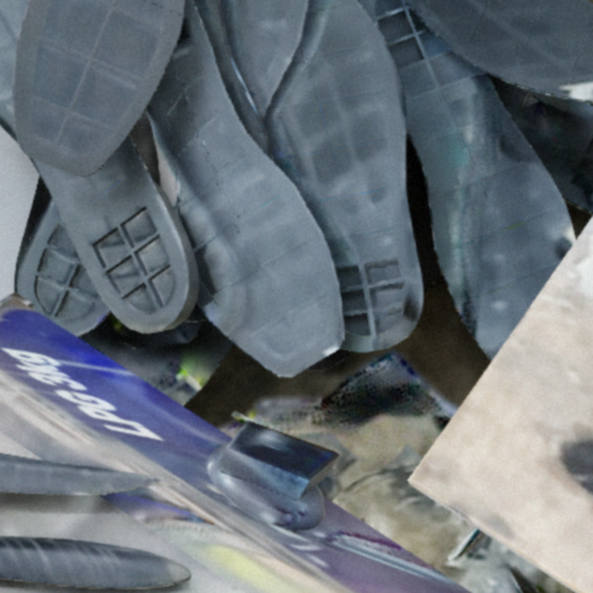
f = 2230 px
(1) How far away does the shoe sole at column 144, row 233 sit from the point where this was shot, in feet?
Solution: 4.5 ft
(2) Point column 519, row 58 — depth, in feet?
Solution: 4.8 ft
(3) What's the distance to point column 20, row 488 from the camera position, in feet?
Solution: 3.4 ft
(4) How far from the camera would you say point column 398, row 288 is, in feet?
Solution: 4.6 ft
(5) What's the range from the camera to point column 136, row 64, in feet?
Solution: 4.3 ft
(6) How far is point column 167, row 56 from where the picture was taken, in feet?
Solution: 4.4 ft
